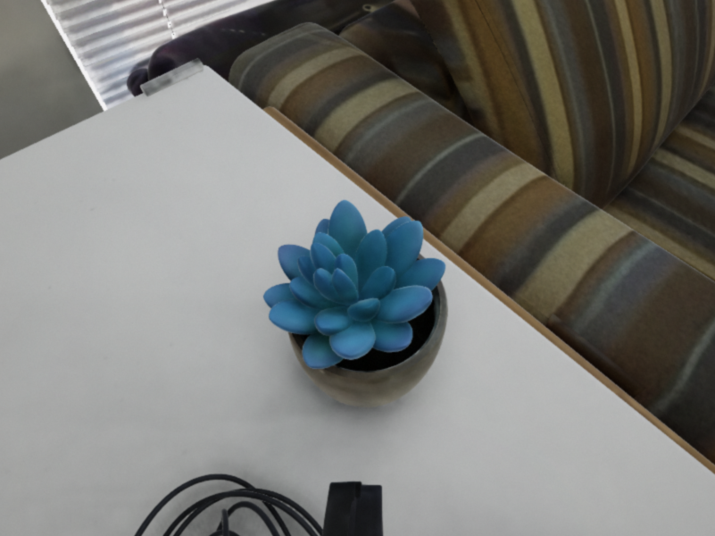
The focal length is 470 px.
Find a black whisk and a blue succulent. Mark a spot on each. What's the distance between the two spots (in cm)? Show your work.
Black whisk: pixel (202, 504), depth ≈ 15.8 cm
Blue succulent: pixel (388, 340), depth ≈ 14.6 cm
Gap in the image plane ≈ 8.5 cm
Depth gap = 15.8 - 14.6 = 1.2 cm
Total distance = √(gap in the image plane² + depth gap²) = √(8.5² + 1.2²) = 8.6 cm
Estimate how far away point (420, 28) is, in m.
0.577
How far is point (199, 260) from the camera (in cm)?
24.6
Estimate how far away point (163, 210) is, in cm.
26.7
